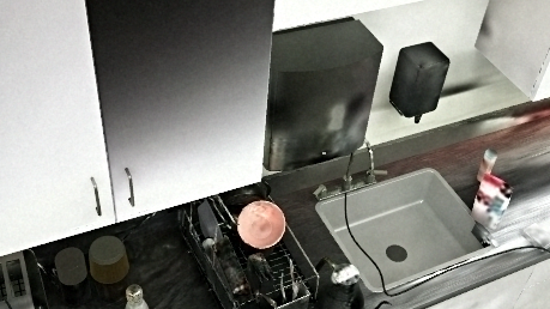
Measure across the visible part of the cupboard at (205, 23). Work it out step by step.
Real size: about 40.0 cm
Opposite edges: (87, 23), (272, 23)
Size in the image = 272 - 87 = 185 px
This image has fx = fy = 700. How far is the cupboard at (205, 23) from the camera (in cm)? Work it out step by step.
Depth = focal length * real size / size in the image = 700 * 40.0 / 185 = 151.4 cm
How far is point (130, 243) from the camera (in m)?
2.282
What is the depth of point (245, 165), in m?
1.832
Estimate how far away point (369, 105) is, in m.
2.116
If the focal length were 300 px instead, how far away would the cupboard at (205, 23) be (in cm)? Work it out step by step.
Depth = focal length * real size / size in the image = 300 * 40.0 / 185 = 64.9 cm
